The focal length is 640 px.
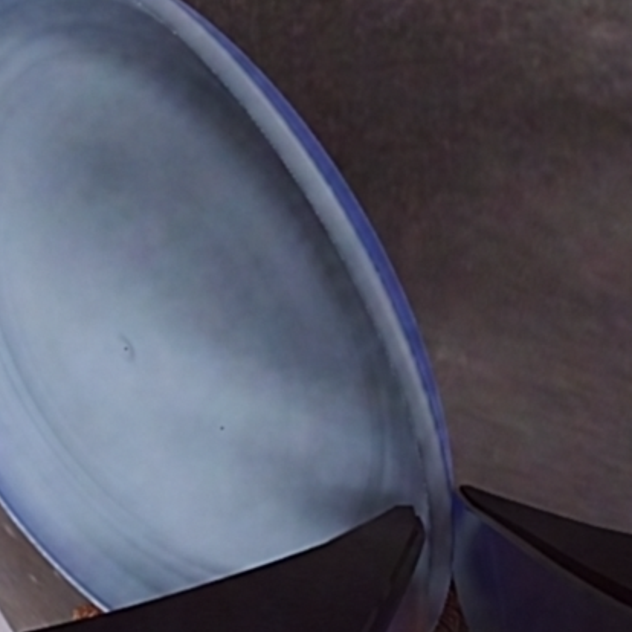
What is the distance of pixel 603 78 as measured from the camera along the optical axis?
0.497 feet

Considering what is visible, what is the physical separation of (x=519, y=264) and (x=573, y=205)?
2.6 centimetres

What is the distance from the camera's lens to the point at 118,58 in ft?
0.406

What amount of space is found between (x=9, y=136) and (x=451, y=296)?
143 mm

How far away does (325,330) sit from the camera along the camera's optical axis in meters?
0.122

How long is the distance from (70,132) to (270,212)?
2.41 inches

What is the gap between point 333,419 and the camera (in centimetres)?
13.1

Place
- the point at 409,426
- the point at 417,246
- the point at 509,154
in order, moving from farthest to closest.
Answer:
1. the point at 417,246
2. the point at 509,154
3. the point at 409,426

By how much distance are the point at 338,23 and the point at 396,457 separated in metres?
0.135

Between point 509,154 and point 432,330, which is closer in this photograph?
point 509,154

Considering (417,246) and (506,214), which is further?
(417,246)

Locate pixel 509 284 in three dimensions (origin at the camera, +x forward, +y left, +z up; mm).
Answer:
(192, -59, 9)

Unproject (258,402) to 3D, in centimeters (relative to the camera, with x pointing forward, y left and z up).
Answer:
(14.2, 1.3, -1.9)

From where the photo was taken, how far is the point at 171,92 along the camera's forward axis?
0.393 feet

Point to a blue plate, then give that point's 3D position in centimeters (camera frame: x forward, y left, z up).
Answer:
[187,293], at (14.0, 2.8, 0.4)

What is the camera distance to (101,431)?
189mm

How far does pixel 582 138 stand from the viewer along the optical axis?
0.162 m

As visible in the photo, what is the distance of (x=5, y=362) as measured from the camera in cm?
20.9
